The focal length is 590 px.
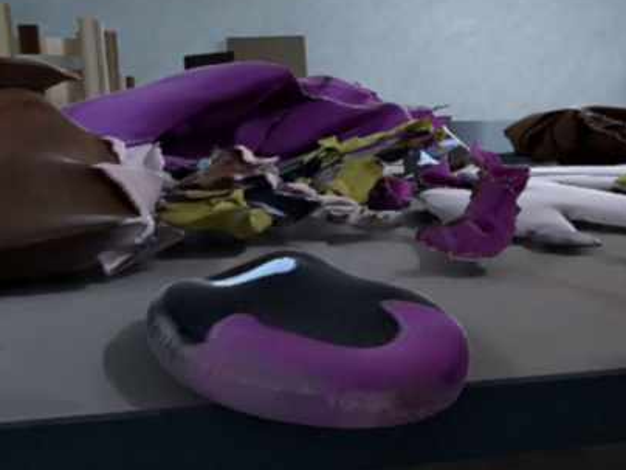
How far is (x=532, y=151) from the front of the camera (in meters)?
1.433

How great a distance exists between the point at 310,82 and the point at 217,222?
0.650m

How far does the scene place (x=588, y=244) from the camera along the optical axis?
0.479 metres

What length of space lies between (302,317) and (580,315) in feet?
0.543

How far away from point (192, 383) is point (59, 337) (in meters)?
0.110

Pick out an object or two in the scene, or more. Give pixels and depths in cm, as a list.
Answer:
- crumpled fabric scraps [227, 193]: 51.2 cm
- yellow triangle scrap [625, 180]: 79.6 cm
- purple fabric strip [498, 224]: 43.5 cm
- yellow fabric scrap [333, 177]: 64.6 cm

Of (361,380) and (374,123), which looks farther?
(374,123)

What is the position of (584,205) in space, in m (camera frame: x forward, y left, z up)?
(0.616, -0.288, 0.031)

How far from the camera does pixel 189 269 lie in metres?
0.438

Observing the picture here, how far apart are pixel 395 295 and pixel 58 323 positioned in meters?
0.182

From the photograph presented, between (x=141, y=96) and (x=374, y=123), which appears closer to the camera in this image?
(x=374, y=123)

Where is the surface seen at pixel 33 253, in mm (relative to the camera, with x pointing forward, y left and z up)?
(390, 182, -12)

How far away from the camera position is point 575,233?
1.593ft

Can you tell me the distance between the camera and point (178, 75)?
3.610 feet

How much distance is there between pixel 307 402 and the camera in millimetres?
200

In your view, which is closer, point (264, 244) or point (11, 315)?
point (11, 315)

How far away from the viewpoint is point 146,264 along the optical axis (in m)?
0.454

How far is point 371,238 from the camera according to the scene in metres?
0.549
